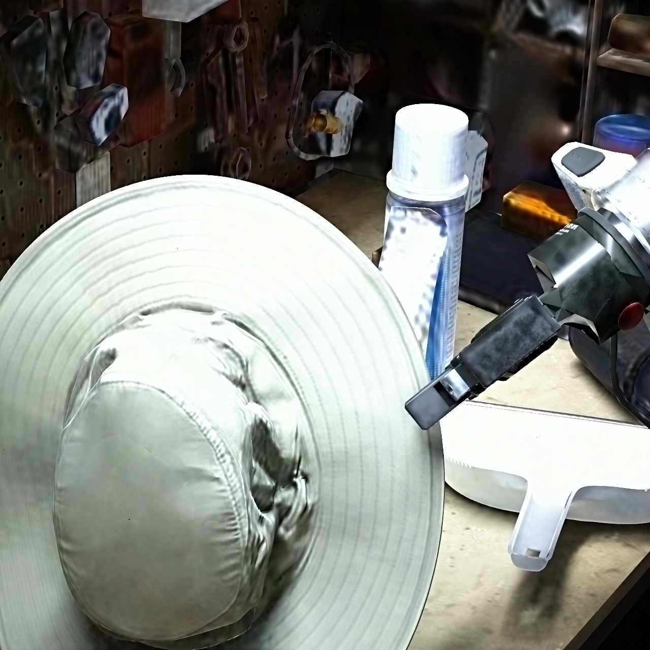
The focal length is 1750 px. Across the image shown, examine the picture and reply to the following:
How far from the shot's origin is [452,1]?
1893 mm

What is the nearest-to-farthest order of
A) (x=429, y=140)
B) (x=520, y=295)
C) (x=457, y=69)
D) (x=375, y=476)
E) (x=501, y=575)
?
(x=375, y=476) → (x=501, y=575) → (x=429, y=140) → (x=520, y=295) → (x=457, y=69)

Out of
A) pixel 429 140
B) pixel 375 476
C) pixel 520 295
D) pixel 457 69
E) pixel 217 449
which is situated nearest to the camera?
pixel 217 449

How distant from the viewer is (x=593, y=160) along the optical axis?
113.6 cm

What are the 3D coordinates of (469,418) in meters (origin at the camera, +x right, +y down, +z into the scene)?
(0.126, 0.081, 1.524)

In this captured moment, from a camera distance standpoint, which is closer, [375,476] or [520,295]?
[375,476]

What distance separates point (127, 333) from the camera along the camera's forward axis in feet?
3.604

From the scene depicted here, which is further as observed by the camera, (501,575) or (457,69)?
(457,69)

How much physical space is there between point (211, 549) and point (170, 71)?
0.800 m

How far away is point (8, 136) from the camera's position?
60.86 inches

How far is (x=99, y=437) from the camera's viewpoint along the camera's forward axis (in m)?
1.037

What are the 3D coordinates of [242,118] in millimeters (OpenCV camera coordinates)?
(-85, -214, 1803)

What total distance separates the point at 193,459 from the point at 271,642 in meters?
0.167

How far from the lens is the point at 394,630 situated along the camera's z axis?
110.2 cm

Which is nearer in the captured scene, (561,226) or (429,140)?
(429,140)

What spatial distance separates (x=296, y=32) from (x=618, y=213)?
34.76 inches

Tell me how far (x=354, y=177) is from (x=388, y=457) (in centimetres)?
97.3

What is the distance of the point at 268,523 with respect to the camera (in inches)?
42.21

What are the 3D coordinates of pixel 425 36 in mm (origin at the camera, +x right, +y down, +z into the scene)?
(111, -318, 1928)

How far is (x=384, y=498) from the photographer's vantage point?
110.2 cm

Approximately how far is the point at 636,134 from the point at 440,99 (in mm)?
270

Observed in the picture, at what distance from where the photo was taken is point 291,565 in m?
1.119

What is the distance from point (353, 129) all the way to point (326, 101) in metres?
0.219
